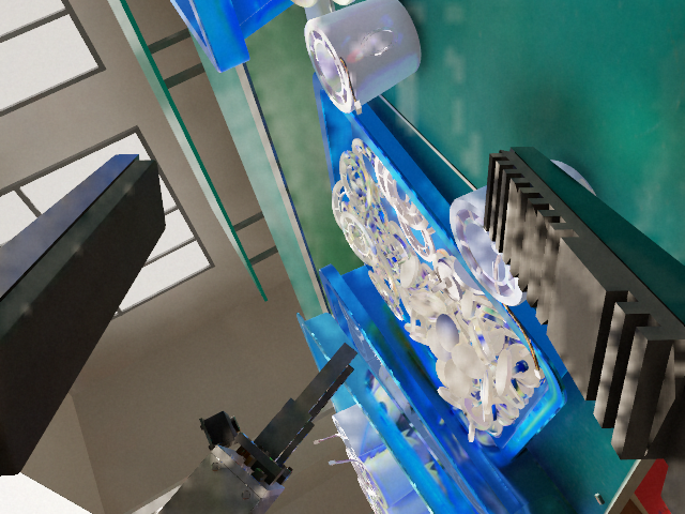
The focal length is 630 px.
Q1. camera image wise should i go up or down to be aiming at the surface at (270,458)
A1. Should be down.

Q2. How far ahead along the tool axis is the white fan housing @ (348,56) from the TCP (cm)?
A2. Approximately 28.3 centimeters.

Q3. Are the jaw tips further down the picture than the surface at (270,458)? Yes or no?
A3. No.

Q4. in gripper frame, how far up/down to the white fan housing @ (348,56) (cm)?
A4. Move 1.7 centimeters down.

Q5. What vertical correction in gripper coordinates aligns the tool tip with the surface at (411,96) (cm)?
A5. Go 5.2 centimeters down.

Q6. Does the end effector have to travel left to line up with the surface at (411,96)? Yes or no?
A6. no

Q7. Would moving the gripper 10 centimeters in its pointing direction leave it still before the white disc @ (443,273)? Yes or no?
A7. yes

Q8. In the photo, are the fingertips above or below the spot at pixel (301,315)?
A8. In the photo, the fingertips are above the spot at pixel (301,315).

